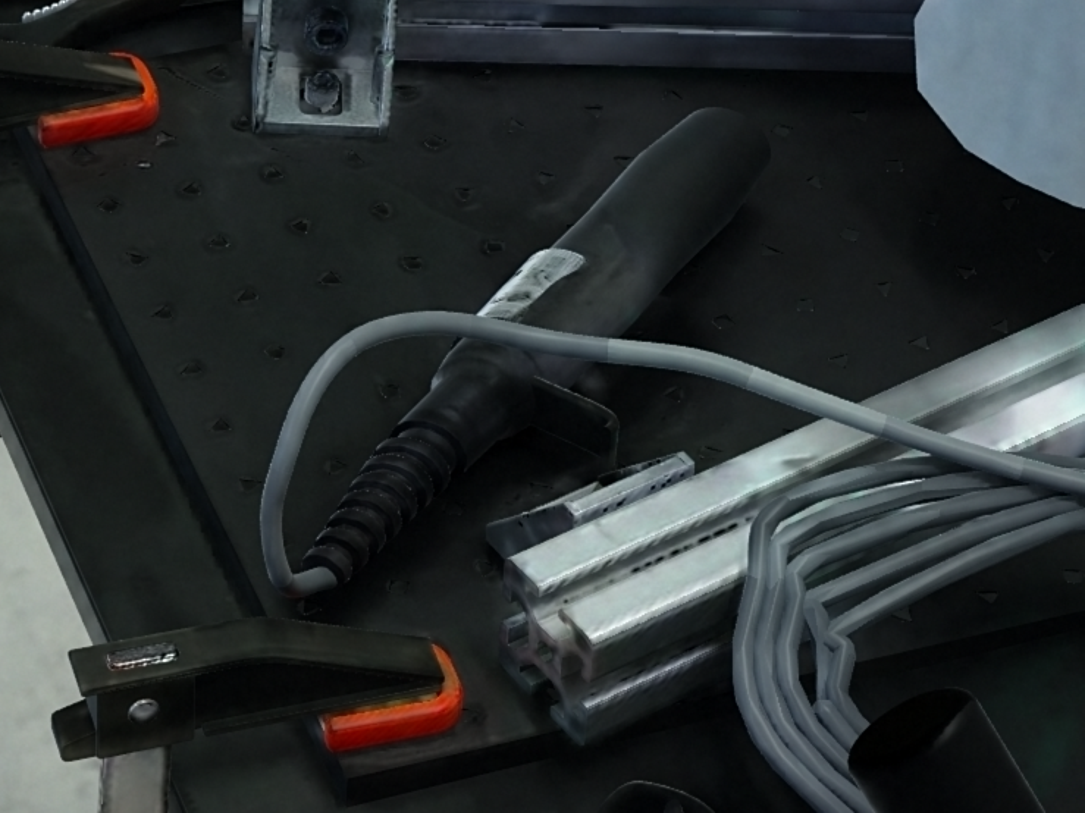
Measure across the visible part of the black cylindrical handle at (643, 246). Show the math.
Actual span ~ 3.1 cm
Endpoints: (597, 200), (673, 276)
Span in pixels = sqrt((673 - 597)**2 + (276 - 200)**2) = 107 px
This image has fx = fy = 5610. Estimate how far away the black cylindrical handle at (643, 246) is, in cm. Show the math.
Distance from the camera = focal length * actual span / span in pixels = 5610 * 3.1 / 107 = 162.5 cm
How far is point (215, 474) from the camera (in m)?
1.551
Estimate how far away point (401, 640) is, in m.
1.474
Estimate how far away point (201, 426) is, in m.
1.566
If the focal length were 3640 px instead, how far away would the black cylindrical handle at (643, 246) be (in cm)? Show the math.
Distance from the camera = focal length * actual span / span in pixels = 3640 * 3.1 / 107 = 105.5 cm
